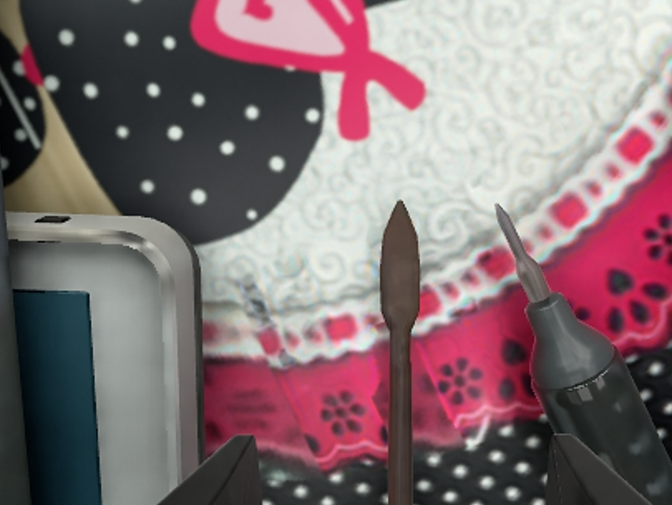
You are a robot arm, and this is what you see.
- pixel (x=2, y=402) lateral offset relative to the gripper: 6.9 cm to the left
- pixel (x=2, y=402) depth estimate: 13.2 cm
